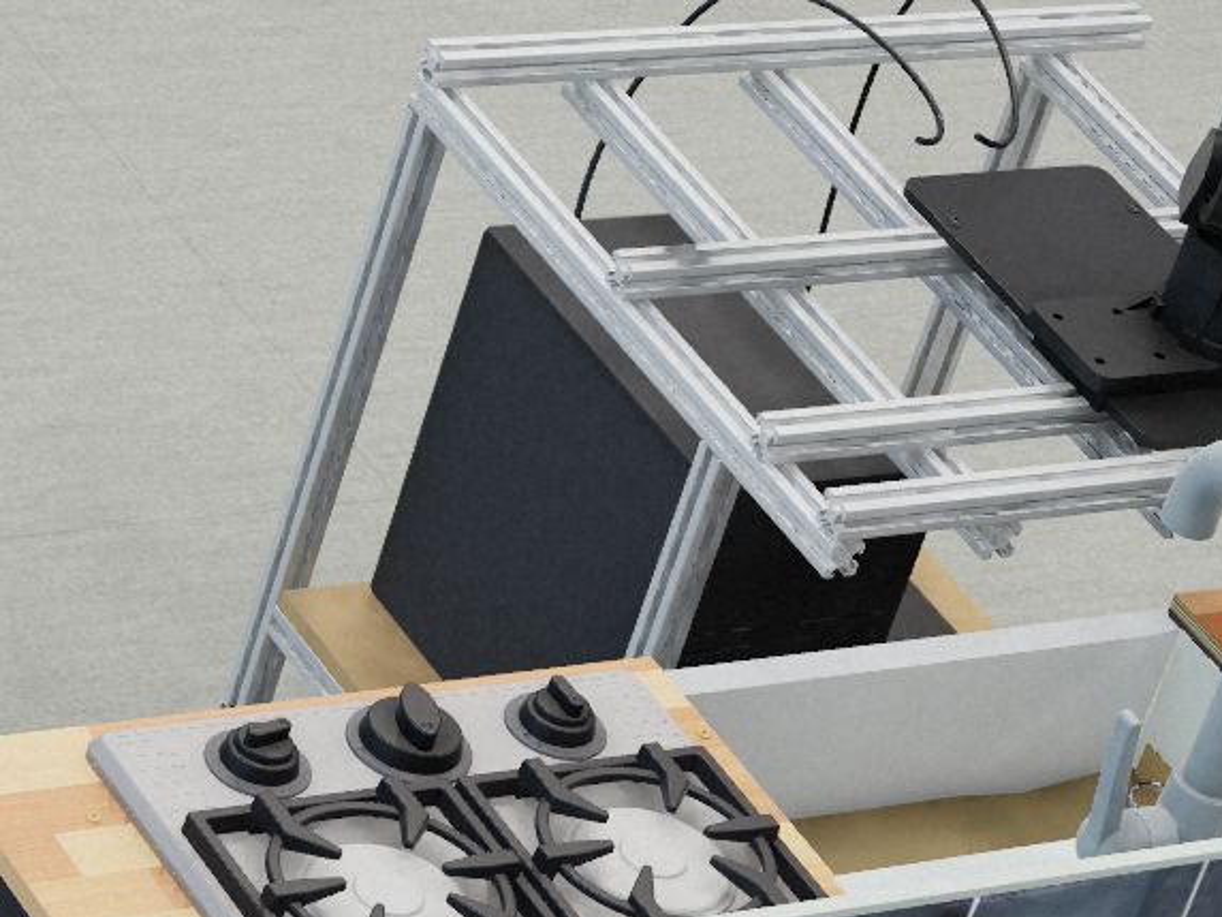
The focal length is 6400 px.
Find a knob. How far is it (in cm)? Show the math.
Position in the image: (400, 738)
Opposite edges: (377, 701), (447, 771)
Apparent size = √((447 − 377)² + (771 − 701)²) = 99 px
Real size ≈ 4.6 cm
Depth = focal length × real size ÷ apparent size = 6400 × 4.6 ÷ 99 = 297.4 cm
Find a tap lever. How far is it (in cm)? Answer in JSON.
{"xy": [1122, 830], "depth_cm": 288.4}
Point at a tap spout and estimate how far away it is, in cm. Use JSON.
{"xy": [1201, 503], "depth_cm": 289.0}
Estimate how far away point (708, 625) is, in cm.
339.3
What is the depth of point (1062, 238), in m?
3.43
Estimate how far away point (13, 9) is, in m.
4.38
